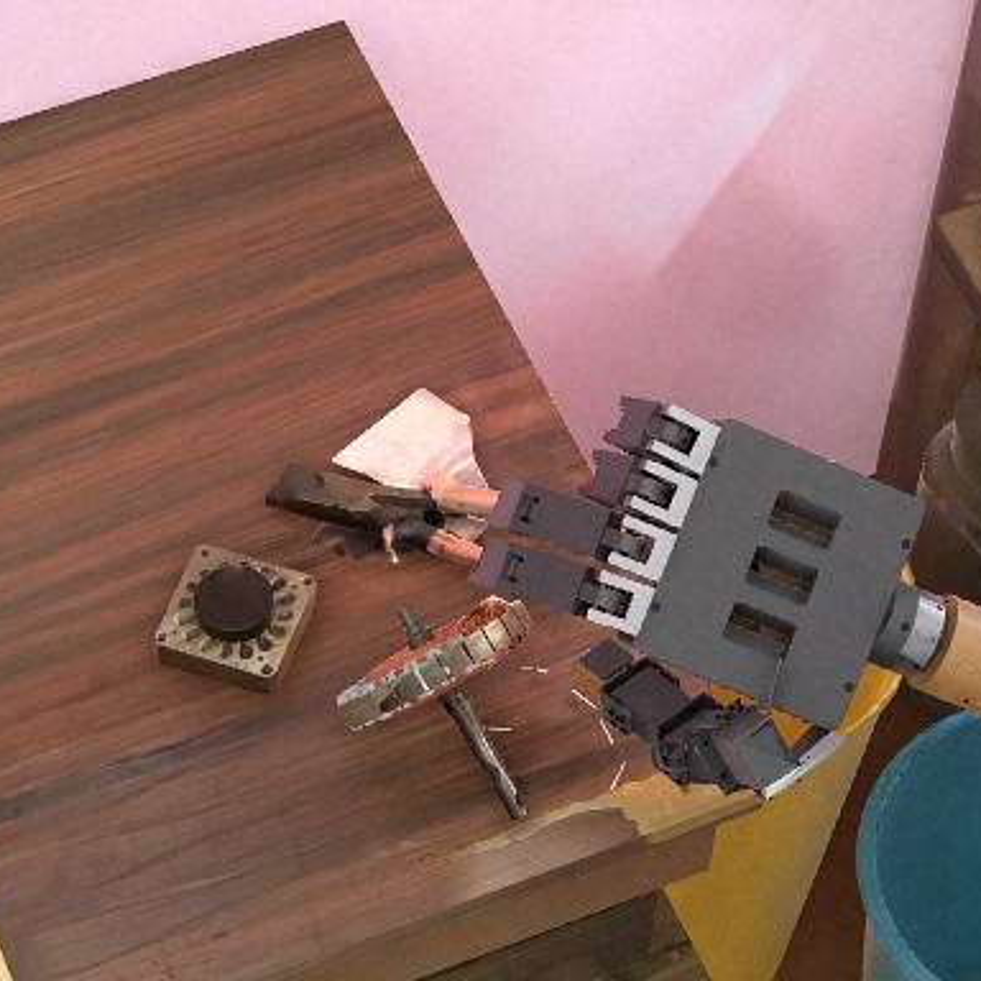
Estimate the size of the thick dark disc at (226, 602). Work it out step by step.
True span: about 4.5 cm
Opposite edges: (194, 602), (272, 602)
Span in the image = 272 - 194 = 78 px
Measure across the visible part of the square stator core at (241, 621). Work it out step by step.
True span: about 7.9 cm
Opposite edges: (171, 600), (298, 639)
Span in the image = sqrt((298 - 171)^2 + (639 - 600)^2) = 133 px
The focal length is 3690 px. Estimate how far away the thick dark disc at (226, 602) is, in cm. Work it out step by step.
Distance = focal length * true span / span in the image = 3690 * 4.5 / 78 = 212.9 cm
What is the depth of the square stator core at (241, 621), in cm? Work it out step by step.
Distance = focal length * true span / span in the image = 3690 * 7.9 / 133 = 219.2 cm
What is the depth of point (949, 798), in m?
2.793
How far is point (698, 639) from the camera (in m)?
1.834
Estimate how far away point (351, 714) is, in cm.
207.9
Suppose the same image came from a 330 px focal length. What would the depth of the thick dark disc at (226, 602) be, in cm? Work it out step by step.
Distance = focal length * true span / span in the image = 330 * 4.5 / 78 = 19.0 cm
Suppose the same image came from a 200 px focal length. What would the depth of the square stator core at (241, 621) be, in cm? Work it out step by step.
Distance = focal length * true span / span in the image = 200 * 7.9 / 133 = 11.9 cm
